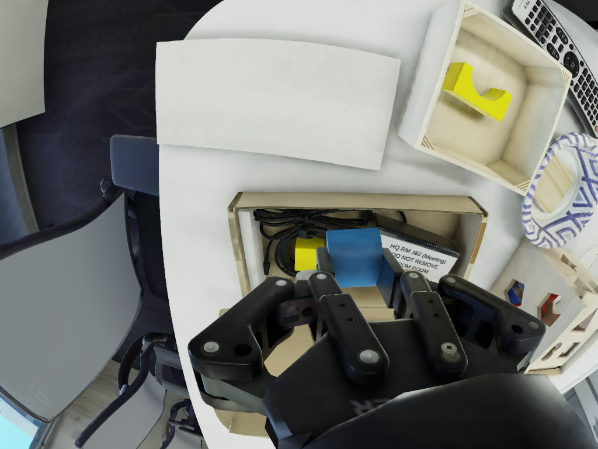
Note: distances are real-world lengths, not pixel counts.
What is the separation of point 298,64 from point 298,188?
0.125 meters

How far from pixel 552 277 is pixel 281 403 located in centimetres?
34.1

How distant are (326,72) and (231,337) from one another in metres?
0.220

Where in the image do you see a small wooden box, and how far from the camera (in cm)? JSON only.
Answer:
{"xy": [522, 128], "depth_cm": 21.1}

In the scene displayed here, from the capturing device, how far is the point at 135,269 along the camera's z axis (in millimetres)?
745

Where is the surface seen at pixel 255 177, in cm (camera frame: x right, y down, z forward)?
(-4.5, -4.9, 28.8)

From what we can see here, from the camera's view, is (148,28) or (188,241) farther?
(148,28)

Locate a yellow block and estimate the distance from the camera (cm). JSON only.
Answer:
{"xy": [462, 80], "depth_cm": 18.9}

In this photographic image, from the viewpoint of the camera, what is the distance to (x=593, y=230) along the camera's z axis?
0.898 ft

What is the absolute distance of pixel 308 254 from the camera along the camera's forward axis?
0.291 meters

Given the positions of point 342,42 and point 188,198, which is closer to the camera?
point 342,42

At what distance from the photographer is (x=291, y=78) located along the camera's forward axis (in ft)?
0.732

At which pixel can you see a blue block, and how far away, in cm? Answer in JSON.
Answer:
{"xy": [364, 265], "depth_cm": 15.7}

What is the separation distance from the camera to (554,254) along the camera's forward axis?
0.866ft

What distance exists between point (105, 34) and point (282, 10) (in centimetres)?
116.6

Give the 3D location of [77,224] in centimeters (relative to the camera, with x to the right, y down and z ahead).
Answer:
(-41.6, -0.1, 41.5)

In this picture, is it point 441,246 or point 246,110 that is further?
point 441,246

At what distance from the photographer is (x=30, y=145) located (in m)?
1.060

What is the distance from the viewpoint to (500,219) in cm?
28.6

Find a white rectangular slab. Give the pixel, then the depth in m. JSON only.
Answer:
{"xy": [341, 127], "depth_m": 0.242}

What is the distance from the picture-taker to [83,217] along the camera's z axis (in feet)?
1.439
